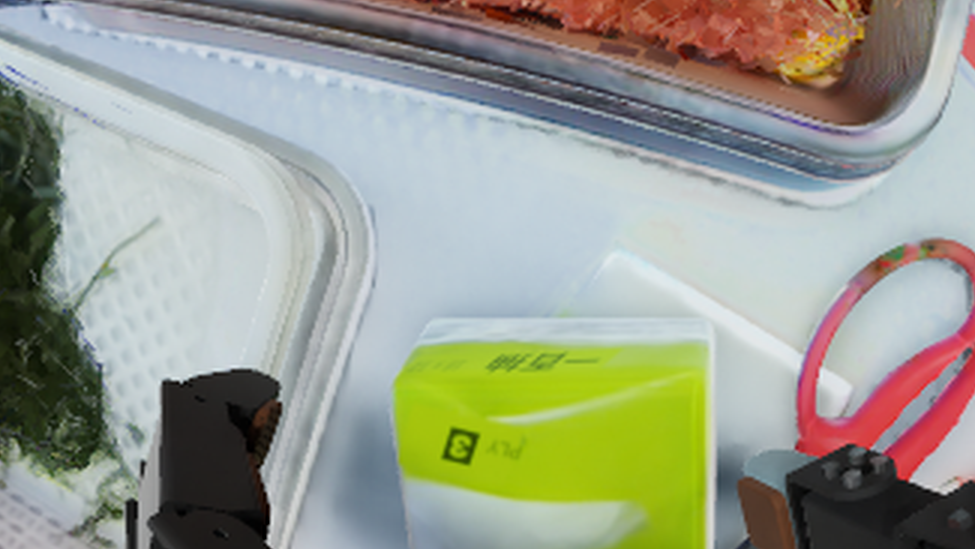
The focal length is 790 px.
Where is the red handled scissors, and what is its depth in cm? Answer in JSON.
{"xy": [943, 421], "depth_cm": 26.0}
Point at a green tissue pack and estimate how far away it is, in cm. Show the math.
Location: (580, 502)
Edges: (396, 462), (717, 462)
Size in pixels = 717 − 396 = 321 px
True size ≈ 9.8 cm
Depth = focal length × true size / size in pixels = 790 × 9.8 / 321 = 24.1 cm
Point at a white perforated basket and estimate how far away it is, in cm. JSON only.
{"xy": [211, 211], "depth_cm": 26.9}
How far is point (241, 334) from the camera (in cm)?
27.9
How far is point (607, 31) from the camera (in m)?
0.240
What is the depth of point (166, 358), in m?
0.283
